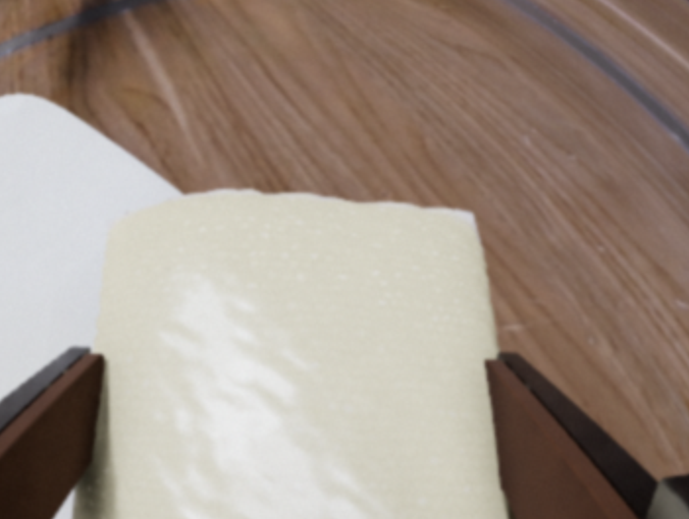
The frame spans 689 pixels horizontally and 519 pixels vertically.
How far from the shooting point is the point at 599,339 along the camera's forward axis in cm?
16.9

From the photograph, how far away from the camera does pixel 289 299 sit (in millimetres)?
85

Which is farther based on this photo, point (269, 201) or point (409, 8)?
point (409, 8)

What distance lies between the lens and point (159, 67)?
0.247 meters

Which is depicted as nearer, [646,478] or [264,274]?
[646,478]

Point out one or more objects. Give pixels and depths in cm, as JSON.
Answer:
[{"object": "pale yellow sheet", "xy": [285, 474], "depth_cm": 7.0}]

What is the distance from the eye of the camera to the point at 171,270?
0.289 feet

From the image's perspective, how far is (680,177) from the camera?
22.9 centimetres

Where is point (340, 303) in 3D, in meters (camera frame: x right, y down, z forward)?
(-0.001, 0.007, 0.085)

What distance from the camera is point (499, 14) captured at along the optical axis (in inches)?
12.08

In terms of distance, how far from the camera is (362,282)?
0.291 feet

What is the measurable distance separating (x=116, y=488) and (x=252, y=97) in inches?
7.77

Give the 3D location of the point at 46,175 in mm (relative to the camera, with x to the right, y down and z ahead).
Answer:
(-115, -36, 179)

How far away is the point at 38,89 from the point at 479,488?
0.280m

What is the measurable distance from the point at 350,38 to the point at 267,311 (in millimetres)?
227

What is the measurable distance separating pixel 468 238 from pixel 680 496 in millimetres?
72

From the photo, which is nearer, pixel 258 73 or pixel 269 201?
pixel 269 201

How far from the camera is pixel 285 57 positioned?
0.254 metres
